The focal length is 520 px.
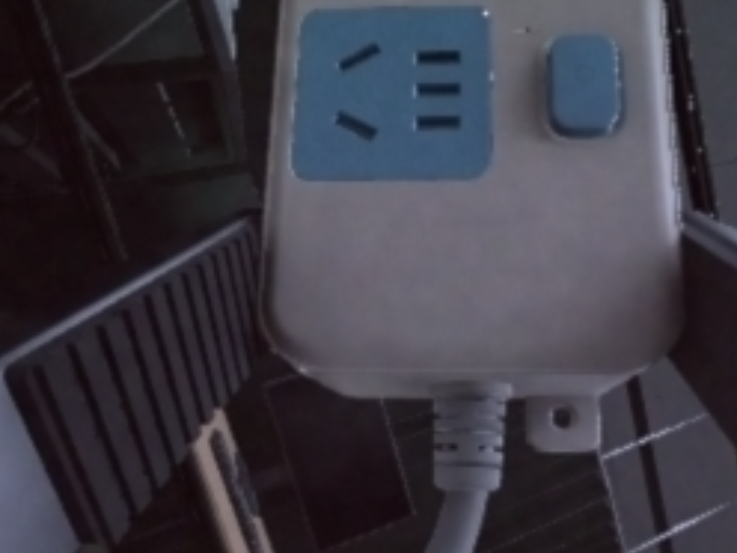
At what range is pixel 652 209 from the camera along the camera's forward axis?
8.1cm

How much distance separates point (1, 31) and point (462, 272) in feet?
4.227

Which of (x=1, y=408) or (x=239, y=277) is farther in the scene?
(x=239, y=277)

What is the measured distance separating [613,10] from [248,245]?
0.075 metres

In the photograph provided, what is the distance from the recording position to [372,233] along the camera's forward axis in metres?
0.089

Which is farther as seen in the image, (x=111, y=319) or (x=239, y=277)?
(x=239, y=277)

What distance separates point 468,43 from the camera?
0.099 meters

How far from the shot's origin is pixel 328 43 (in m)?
0.104

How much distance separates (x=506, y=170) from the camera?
8.9 cm

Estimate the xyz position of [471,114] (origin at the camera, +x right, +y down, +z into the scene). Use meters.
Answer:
(0.019, -0.026, 0.094)

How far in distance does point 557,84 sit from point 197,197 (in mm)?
1737

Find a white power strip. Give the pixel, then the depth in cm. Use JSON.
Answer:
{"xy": [512, 212], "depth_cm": 8.6}

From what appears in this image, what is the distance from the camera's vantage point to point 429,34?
10.1 centimetres

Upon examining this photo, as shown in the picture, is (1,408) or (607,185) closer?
(1,408)

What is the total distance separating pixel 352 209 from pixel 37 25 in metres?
1.079

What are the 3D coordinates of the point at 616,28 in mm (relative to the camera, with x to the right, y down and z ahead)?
(45, -42, 95)

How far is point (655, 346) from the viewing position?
0.242 feet

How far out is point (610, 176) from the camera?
8.5cm
